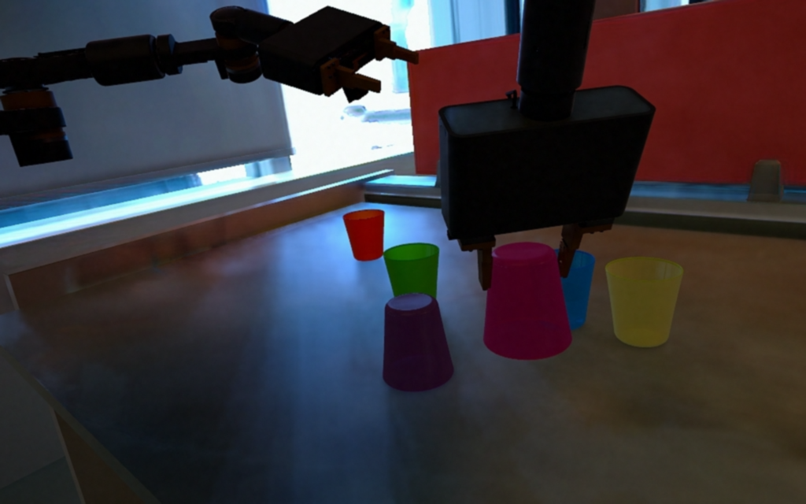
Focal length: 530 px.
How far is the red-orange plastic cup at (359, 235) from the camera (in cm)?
98.6
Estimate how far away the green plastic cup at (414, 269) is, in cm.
72.7
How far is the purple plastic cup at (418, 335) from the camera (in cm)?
55.1
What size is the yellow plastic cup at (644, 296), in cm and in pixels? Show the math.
Physical span ≈ 10.6 cm
Endpoints: (644, 257), (644, 347)
Apparent span = 347 - 257 = 90 px
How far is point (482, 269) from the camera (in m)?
0.443
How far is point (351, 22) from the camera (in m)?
0.678
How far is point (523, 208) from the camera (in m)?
0.387
